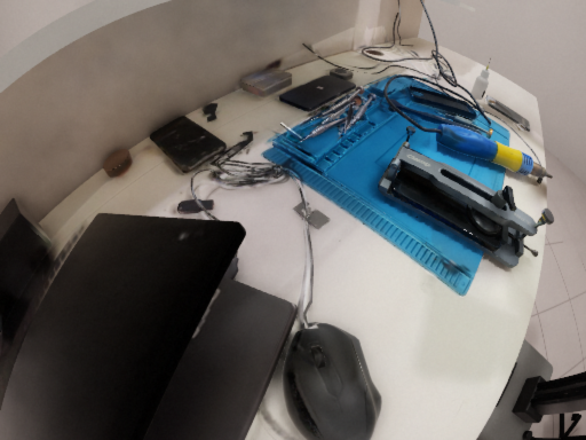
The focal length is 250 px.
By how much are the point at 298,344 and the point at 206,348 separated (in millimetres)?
71

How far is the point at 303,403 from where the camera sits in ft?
0.459

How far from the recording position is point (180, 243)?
0.404 feet

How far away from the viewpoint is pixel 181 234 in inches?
5.06

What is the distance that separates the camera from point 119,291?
11.8 cm

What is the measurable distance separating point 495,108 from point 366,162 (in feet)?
1.557

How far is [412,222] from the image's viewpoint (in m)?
0.260

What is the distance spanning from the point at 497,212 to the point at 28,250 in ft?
1.906

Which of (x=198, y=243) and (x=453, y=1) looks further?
(x=453, y=1)

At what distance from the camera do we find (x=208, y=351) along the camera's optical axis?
0.167 meters

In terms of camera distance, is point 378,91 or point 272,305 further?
point 378,91

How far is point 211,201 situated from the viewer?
27.7 cm

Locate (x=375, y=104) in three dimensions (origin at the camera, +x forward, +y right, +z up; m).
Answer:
(0.401, 0.147, 0.203)

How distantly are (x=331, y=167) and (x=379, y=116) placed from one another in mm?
165

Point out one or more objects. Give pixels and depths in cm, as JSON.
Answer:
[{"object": "white needle bottle", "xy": [478, 91], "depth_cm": 45.9}, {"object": "black phone", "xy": [197, 149], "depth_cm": 33.1}, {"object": "black computer mouse", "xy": [340, 392], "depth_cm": 14.1}, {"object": "grey clamp holder", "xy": [488, 209], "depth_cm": 21.5}]

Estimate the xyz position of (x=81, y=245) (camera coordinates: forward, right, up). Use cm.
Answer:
(19.8, -21.8, -2.7)

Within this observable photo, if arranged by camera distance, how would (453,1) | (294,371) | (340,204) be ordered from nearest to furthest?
(294,371), (340,204), (453,1)

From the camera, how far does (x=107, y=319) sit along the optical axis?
0.351 feet
